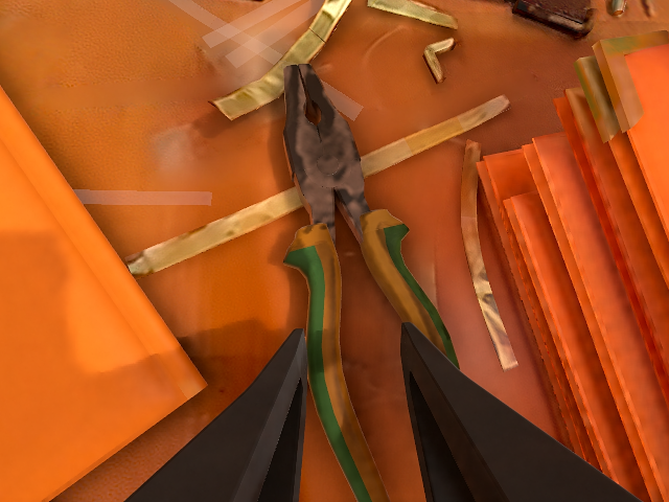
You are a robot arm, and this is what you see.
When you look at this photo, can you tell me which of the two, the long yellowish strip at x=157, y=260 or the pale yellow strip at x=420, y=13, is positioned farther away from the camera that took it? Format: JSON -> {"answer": "pale yellow strip"}
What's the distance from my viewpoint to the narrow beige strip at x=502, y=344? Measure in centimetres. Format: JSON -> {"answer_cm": 14.1}
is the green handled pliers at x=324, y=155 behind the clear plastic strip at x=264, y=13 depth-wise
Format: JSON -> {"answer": false}
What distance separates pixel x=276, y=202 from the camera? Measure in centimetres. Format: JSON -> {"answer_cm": 13.8}
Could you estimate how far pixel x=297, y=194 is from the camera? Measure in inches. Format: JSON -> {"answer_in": 5.5}
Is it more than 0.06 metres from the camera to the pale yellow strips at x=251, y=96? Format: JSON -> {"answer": true}
